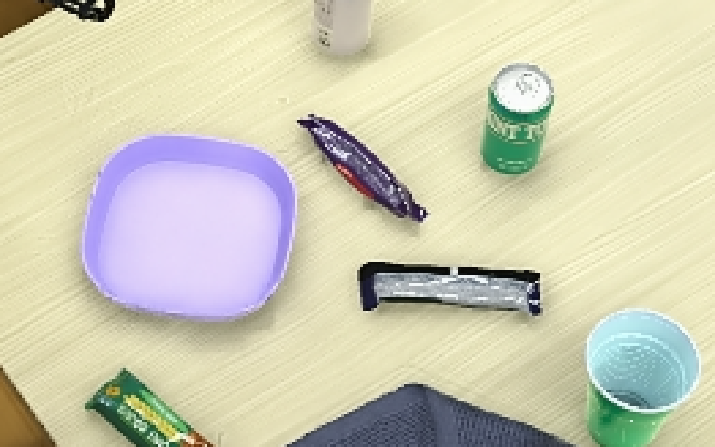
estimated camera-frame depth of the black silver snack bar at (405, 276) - 166 cm
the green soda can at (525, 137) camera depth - 169 cm
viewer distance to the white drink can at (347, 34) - 177 cm
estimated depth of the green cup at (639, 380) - 161 cm
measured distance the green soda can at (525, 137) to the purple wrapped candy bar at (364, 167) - 15 cm
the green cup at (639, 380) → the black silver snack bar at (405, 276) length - 22 cm
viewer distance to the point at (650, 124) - 179 cm
